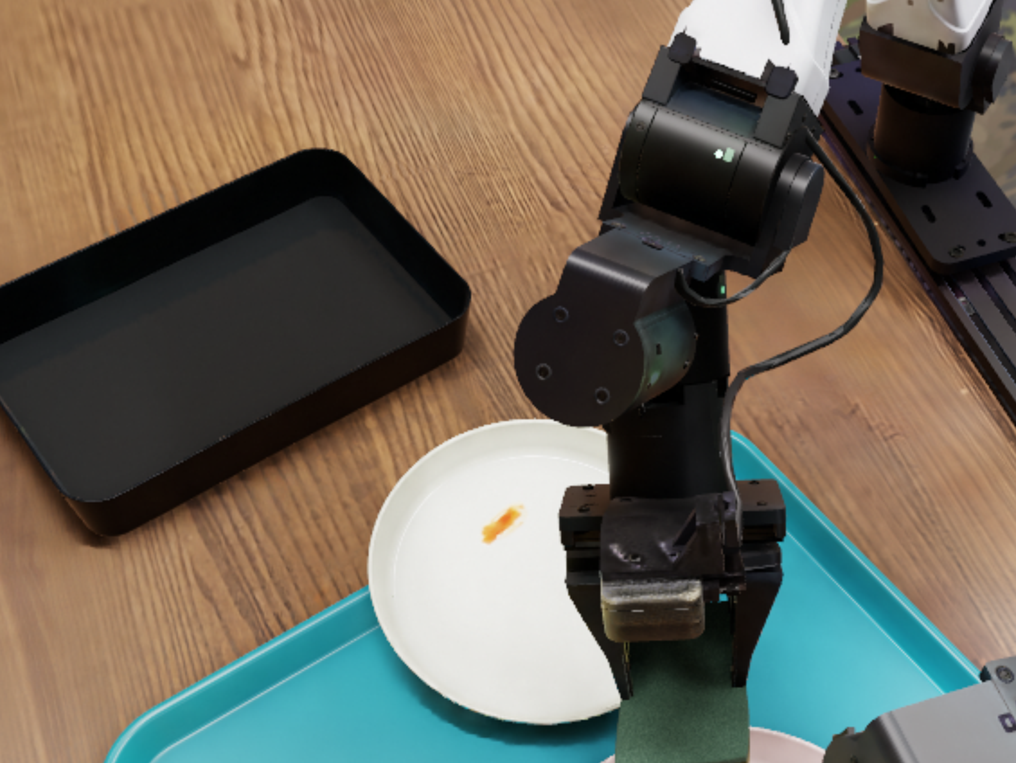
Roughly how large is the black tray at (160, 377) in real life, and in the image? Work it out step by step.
True size ≈ 26.7 cm
Edge pixels: (19, 432), (411, 223)
Size in the image = √((411 - 19)² + (432 - 223)²) = 444 px
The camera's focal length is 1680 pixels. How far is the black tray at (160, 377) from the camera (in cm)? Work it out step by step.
Depth = focal length × true size / size in the image = 1680 × 26.7 / 444 = 101.0 cm
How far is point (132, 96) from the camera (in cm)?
118.5
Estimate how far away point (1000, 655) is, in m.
0.917
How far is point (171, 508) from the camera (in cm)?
95.6
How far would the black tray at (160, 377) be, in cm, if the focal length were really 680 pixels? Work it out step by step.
Depth = focal length × true size / size in the image = 680 × 26.7 / 444 = 40.9 cm
